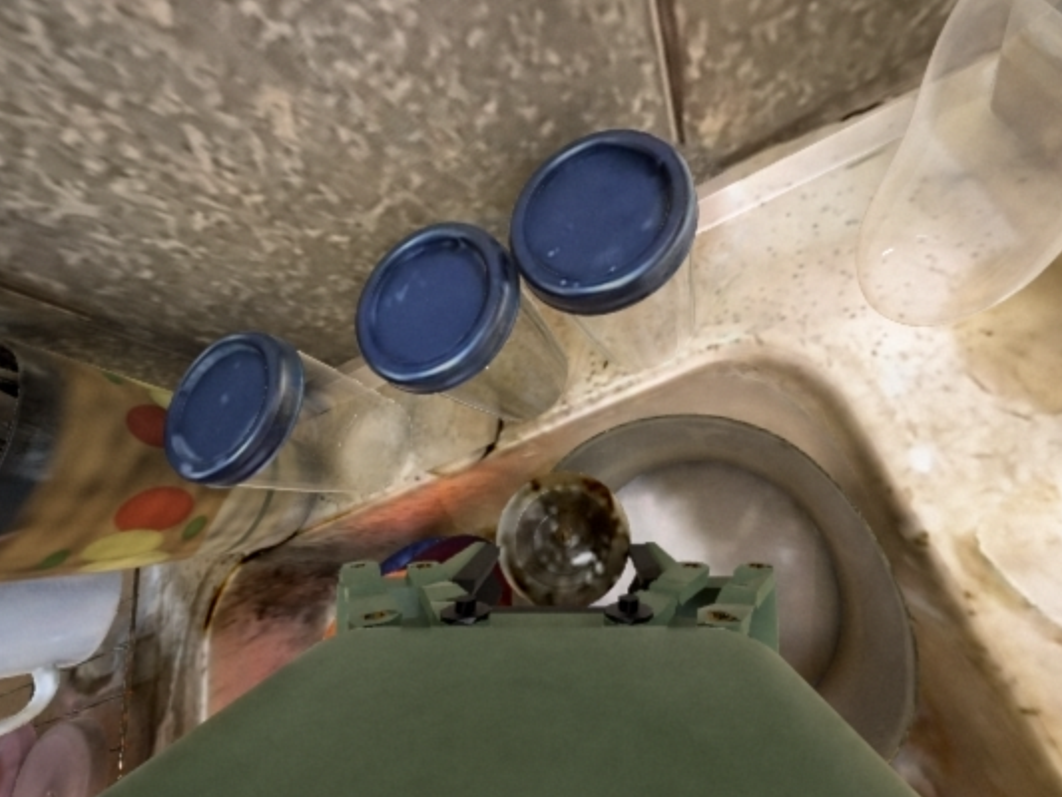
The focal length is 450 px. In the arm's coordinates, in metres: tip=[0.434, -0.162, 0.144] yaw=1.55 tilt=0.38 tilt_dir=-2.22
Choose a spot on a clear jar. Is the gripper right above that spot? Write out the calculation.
Clear jar: pixel (333, 455)
Spot straight below the gripper: (630, 559)
Error right in the picture ~ -0.141 m
Error up in the picture ~ 0.058 m
Picture right, in the arm's axes = (cos(yaw), sin(yaw)) = (cos(1.55), sin(1.55)) = (0.021, 1.000)
Picture up, in the arm's axes = (-sin(yaw), cos(yaw)) = (-1.000, 0.021)
Move = error right * picture right + error up * picture up = -0.141 * (0.021, 1.000) + 0.058 * (-1.000, 0.021) = (-0.061, -0.140) m
Goal = tip + move = (0.434, -0.162) + (-0.061, -0.140) = (0.373, -0.302) m
Length of the move = sqrt((-0.061)**2 + (-0.140)**2) = 0.153 m
Lined up (within 0.02 m)? 0.153 >= 0.02, so no
